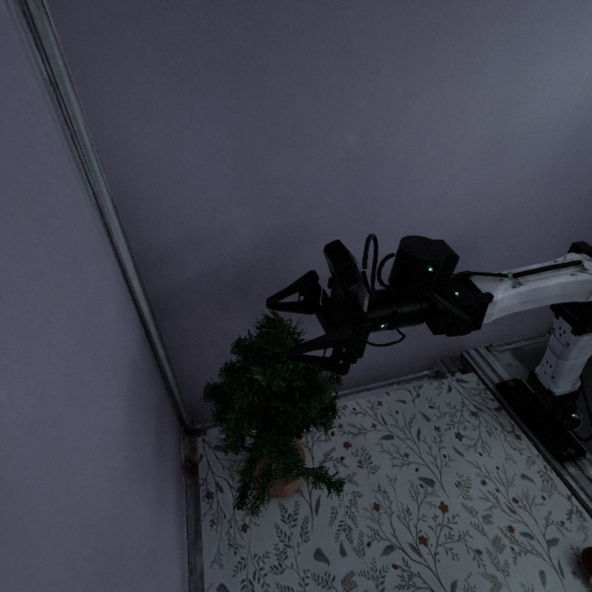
Query: Which of the surface at (289, 39) and the surface at (252, 232) is at the front, depth-wise?
Result: the surface at (289, 39)
Query: Give the 3D distance separating the surface at (509, 188) and the surface at (194, 313). (Unit: m) Round it.
Result: 0.62m
Query: Tell me the distance between the surface at (492, 322) and the surface at (252, 232). (Unit: m) Round it.
Result: 0.69m
Query: Would the surface at (509, 188) be more than 0.3m from the camera in this shot? (yes/no)
Result: yes
Query: Find the distance between the surface at (227, 290) and the camera. (Unit: m) Round it.
Result: 0.63m
Query: Depth check: which is nearer the camera, the surface at (492, 322) or the surface at (194, 313)?
Result: the surface at (194, 313)
Query: How far away from the viewer does the surface at (504, 16) sit, in m? Round it.
Result: 0.46m
